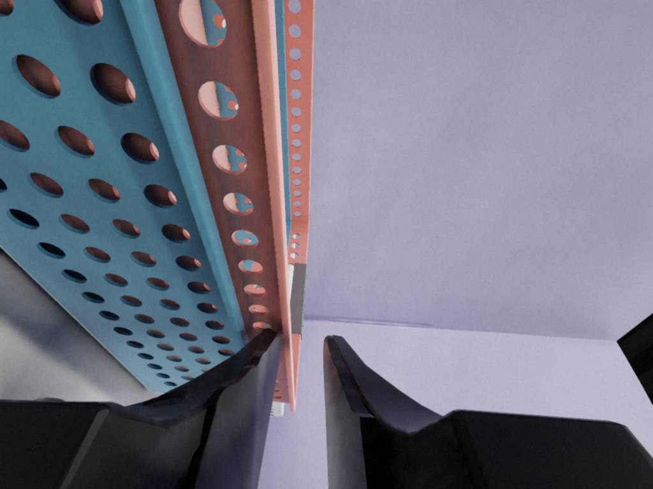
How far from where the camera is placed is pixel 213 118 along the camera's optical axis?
0.072 metres

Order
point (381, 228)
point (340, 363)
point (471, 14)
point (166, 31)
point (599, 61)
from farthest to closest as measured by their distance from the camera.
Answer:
point (381, 228) → point (599, 61) → point (471, 14) → point (340, 363) → point (166, 31)

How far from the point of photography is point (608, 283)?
680mm

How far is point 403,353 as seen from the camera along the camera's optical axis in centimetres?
75.8

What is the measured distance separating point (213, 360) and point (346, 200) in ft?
1.395

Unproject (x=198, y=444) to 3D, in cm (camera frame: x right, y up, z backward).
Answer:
(-2.3, -3.6, -5.6)

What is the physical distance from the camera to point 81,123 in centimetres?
7.2

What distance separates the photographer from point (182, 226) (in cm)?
9.5

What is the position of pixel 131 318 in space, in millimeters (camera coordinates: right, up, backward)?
(-90, -34, -141)

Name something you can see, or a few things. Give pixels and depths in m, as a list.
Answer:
- blue container (73,51): 0.061 m

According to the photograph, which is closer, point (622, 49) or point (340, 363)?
point (340, 363)

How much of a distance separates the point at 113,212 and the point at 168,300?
53 mm

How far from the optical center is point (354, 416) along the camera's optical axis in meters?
0.071

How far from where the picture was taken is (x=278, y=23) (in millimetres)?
221

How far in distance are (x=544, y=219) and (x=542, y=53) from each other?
0.294 m

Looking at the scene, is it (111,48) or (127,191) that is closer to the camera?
(111,48)

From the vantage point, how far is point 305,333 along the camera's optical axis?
783 millimetres

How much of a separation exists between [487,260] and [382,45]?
0.467 meters
